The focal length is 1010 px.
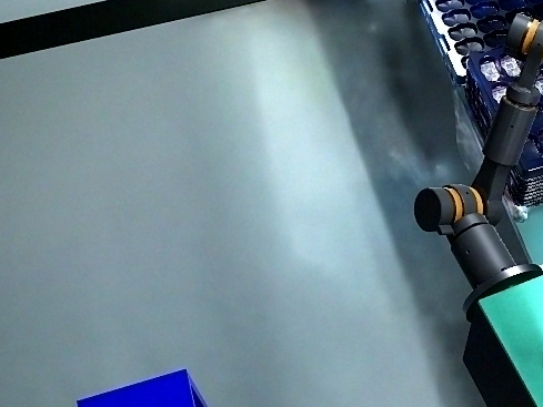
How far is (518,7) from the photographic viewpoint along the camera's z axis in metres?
2.655

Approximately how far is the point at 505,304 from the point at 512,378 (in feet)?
0.421

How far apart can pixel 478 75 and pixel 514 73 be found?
89mm

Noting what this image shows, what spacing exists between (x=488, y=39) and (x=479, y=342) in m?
1.099

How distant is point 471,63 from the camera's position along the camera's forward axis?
2.390m

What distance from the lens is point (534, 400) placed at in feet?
5.265

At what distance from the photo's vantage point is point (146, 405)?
2557 millimetres

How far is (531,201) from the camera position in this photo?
2313 millimetres

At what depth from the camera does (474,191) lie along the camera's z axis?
1924 millimetres

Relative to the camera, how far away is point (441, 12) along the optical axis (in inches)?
104.74

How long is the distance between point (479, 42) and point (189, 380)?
1.152 meters

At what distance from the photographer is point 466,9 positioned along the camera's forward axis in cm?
265.4

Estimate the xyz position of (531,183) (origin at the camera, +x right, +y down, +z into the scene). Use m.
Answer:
(0.588, -0.046, 2.240)

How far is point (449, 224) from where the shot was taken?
188.3cm

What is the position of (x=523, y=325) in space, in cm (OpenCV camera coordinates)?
(42.8, 20.8, 168.1)

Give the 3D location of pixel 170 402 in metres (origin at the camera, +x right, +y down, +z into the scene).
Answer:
(-0.249, 0.495, 2.552)
